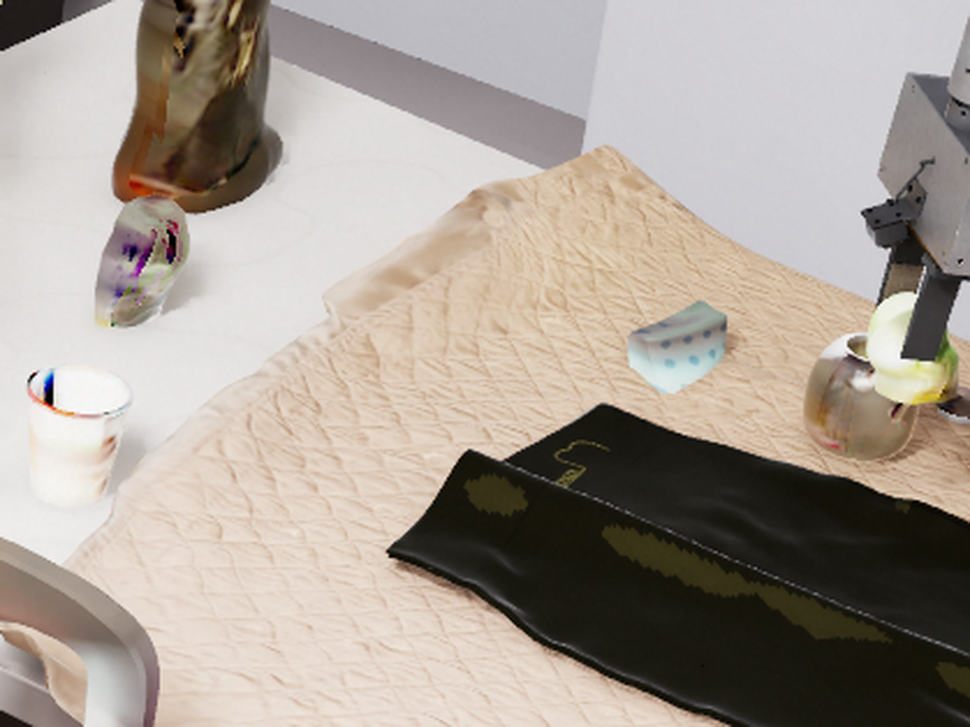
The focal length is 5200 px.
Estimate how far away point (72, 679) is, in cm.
339.4
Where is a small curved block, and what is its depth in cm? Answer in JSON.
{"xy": [658, 346], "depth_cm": 391.6}
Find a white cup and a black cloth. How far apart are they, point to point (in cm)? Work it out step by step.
White cup: at (75, 475), depth: about 360.2 cm
Black cloth: at (890, 674), depth: about 357.1 cm
Difference in the image plane: about 58.0 cm
Depth difference = 360.2 - 357.1 = 3.1 cm
Straight-line distance = sqrt(difference in the image plane^2 + depth difference^2) = sqrt(58.0^2 + 3.1^2) = 58.1 cm
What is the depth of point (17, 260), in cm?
392.5
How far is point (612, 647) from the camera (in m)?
3.56
